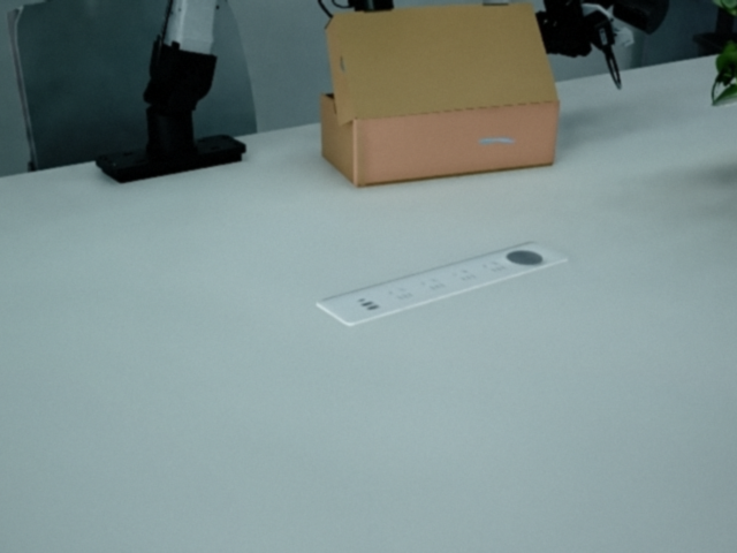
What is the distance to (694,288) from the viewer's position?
1.09 meters

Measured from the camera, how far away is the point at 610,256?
1.17 m

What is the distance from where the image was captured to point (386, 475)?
0.78 m

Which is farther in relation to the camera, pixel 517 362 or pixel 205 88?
pixel 205 88

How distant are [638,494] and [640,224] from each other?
1.863 feet

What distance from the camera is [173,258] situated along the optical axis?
1150 mm

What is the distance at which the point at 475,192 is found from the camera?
136.0 cm

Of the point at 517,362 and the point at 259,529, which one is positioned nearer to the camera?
the point at 259,529

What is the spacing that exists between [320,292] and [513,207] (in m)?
0.34

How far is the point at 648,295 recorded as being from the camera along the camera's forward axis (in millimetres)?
1072

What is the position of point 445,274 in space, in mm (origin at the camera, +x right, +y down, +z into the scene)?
(81, -2, 1110)

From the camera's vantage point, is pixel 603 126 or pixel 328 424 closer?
pixel 328 424

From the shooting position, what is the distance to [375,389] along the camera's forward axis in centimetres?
89.1

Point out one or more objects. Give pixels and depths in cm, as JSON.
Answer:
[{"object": "white power strip", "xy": [400, 296], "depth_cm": 105.8}, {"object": "brown cardboard box", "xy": [492, 83], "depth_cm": 140.8}]

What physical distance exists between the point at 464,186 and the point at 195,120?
89.6cm

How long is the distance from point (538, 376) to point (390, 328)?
0.511 ft

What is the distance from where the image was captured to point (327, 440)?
0.82 metres

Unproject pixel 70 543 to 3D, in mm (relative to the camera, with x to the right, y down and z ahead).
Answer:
(-198, 178, 701)
